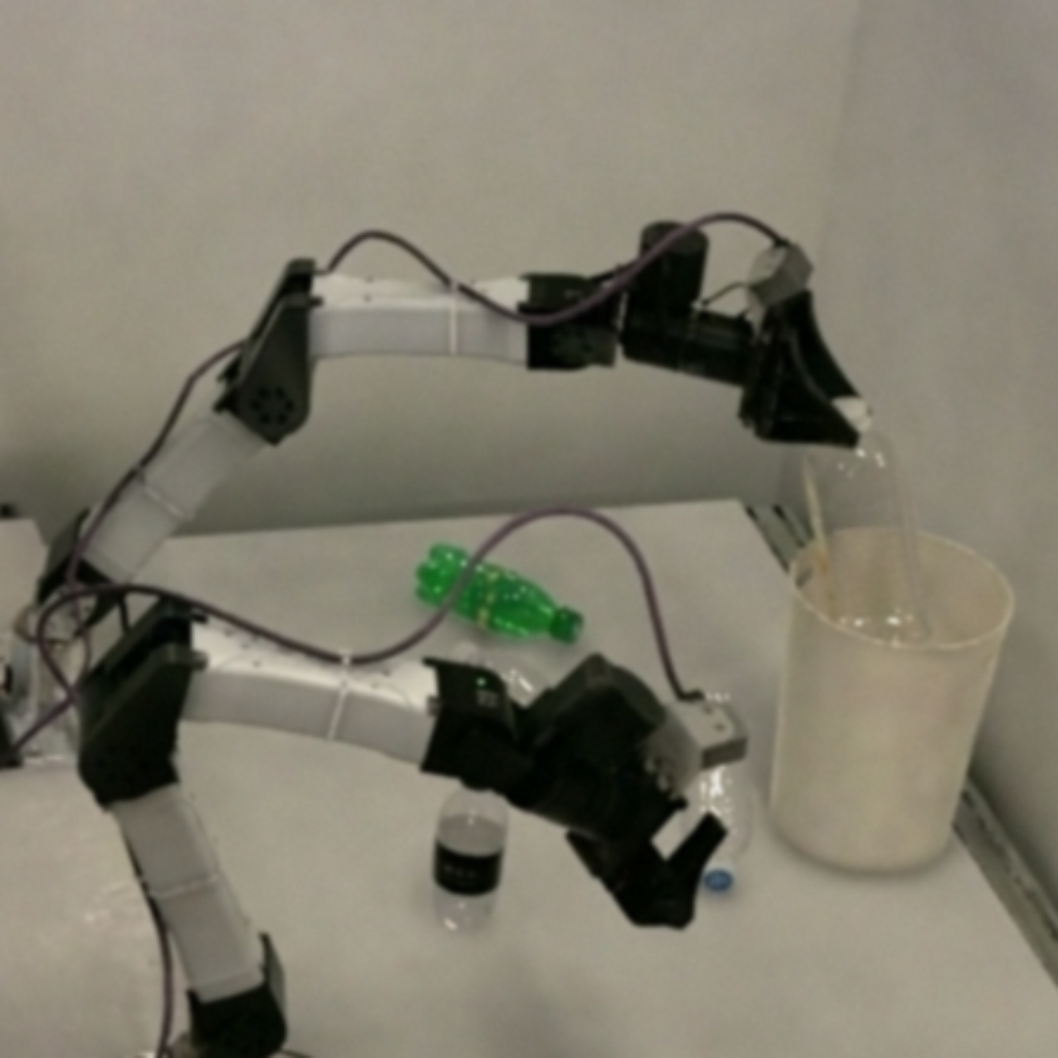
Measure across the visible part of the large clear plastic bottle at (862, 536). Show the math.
Physical size: about 8.5 cm
Edges: (816, 544), (915, 527)
Apparent size = sqrt((915 - 816)^2 + (544 - 527)^2) = 100 px
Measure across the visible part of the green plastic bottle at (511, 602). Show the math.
Physical size: about 5.8 cm
Edges: (498, 635), (522, 579)
Apparent size = sqrt((522 - 498)^2 + (635 - 579)^2) = 61 px
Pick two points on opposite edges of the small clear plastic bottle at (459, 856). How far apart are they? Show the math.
Physical size: about 5.9 cm
Edges: (432, 853), (502, 863)
Apparent size = sqrt((502 - 432)^2 + (863 - 853)^2) = 71 px
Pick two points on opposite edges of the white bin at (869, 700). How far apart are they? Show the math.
Physical size: about 17.5 cm
Edges: (780, 693), (984, 711)
Apparent size = sqrt((984 - 780)^2 + (711 - 693)^2) = 205 px
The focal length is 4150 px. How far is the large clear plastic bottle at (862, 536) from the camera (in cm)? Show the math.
Distance from the camera = focal length * physical size / apparent size = 4150 * 8.5 / 100 = 352.8 cm
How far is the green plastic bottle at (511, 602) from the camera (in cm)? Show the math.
Distance from the camera = focal length * physical size / apparent size = 4150 * 5.8 / 61 = 394.6 cm
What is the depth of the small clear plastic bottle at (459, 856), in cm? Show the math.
Distance from the camera = focal length * physical size / apparent size = 4150 * 5.9 / 71 = 344.9 cm
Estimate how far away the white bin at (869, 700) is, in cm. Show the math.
Distance from the camera = focal length * physical size / apparent size = 4150 * 17.5 / 205 = 354.3 cm
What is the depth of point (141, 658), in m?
2.98
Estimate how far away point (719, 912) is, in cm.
352.8
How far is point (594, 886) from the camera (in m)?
3.54
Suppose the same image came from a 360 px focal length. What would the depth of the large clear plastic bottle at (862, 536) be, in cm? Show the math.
Distance from the camera = focal length * physical size / apparent size = 360 * 8.5 / 100 = 30.6 cm
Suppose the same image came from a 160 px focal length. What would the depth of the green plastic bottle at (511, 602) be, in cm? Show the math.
Distance from the camera = focal length * physical size / apparent size = 160 * 5.8 / 61 = 15.2 cm
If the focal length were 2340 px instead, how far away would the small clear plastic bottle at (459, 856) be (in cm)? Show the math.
Distance from the camera = focal length * physical size / apparent size = 2340 * 5.9 / 71 = 194.5 cm
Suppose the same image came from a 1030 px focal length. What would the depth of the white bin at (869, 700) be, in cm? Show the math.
Distance from the camera = focal length * physical size / apparent size = 1030 * 17.5 / 205 = 87.9 cm
